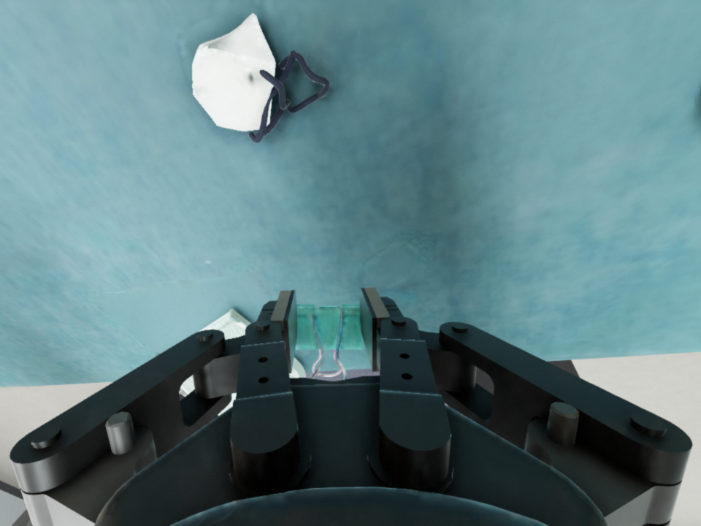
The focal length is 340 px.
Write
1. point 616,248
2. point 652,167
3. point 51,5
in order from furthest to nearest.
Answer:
point 616,248 → point 652,167 → point 51,5

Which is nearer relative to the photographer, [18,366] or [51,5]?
[51,5]

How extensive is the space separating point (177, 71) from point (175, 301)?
19.1 cm

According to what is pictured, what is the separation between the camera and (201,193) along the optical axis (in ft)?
0.70

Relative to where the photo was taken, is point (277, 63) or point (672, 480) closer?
point (672, 480)

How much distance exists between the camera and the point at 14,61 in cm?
16.7

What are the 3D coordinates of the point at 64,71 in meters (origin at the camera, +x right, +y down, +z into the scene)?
(-0.159, -0.106, 0.169)

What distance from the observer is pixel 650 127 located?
0.18 m

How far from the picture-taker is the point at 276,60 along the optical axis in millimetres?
165

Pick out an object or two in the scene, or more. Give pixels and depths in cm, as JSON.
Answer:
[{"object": "teal binder clip", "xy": [336, 334], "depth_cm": 15.9}]

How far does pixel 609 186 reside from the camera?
200mm

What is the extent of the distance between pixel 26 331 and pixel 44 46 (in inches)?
12.91

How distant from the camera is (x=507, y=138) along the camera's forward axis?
18.6 centimetres

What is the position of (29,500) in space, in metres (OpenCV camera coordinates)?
(-0.063, 0.047, 0.059)

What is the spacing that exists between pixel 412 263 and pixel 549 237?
0.08m

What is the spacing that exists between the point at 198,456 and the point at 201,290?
0.23m

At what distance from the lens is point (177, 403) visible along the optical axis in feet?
0.29

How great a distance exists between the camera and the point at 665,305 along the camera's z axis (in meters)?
0.25
